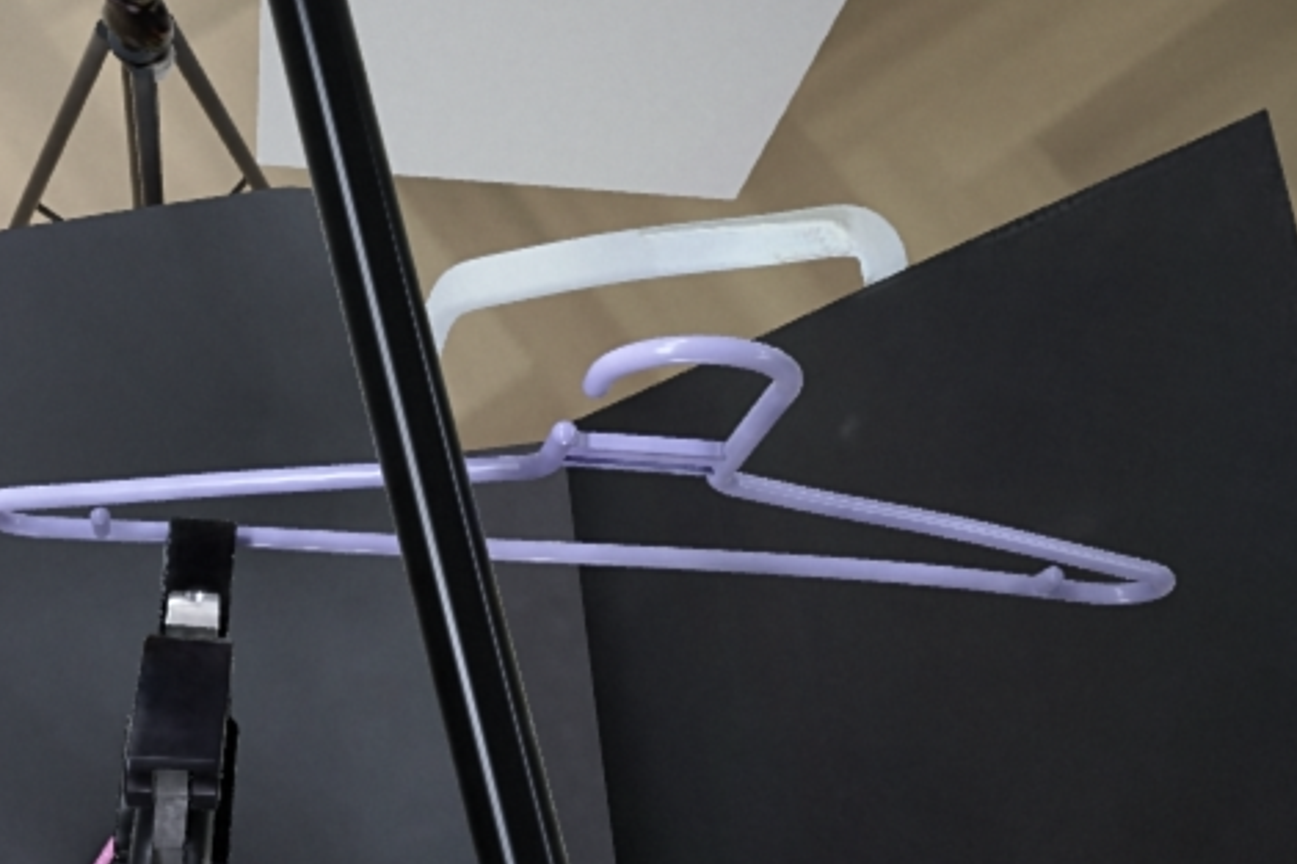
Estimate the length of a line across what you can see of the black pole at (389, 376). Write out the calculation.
Real size ≈ 2.2 cm
Edge pixels: (359, 384), (440, 363)
Apparent size = √((440 - 359)² + (384 - 363)²) = 84 px
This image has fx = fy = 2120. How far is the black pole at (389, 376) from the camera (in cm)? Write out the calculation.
Depth = focal length · real size / apparent size = 2120 · 2.2 / 84 = 55.5 cm
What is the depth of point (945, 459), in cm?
135.0
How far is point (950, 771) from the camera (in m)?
1.320
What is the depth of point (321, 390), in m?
1.345
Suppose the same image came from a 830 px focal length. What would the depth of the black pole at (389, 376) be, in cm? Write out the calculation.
Depth = focal length · real size / apparent size = 830 · 2.2 / 84 = 21.7 cm
